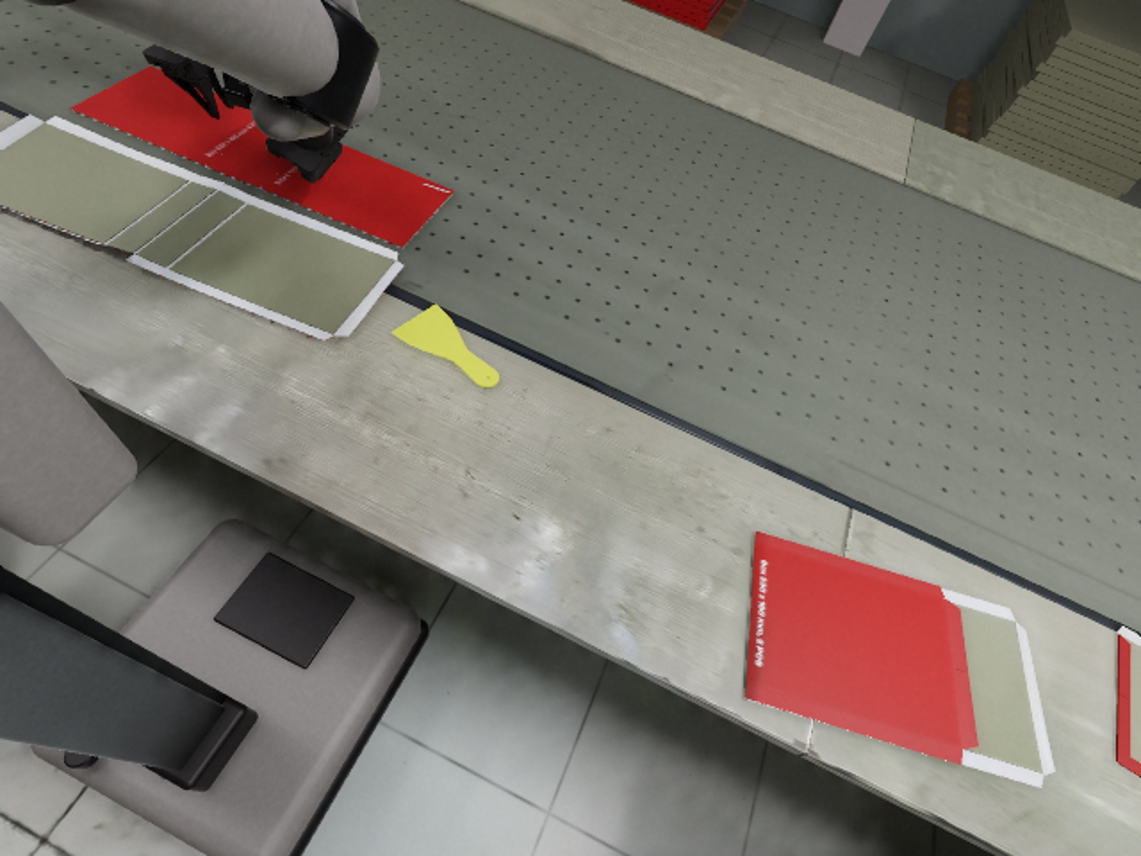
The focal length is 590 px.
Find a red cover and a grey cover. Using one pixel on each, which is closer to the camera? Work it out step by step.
Red cover: at (890, 664), depth ≈ 64.1 cm
Grey cover: at (195, 241), depth ≈ 79.0 cm
Comparison: 64.1 < 79.0
Answer: red cover
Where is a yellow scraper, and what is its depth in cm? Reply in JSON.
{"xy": [430, 321], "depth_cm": 78.9}
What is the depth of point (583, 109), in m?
1.155
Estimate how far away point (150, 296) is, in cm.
73.6
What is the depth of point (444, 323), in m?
0.791
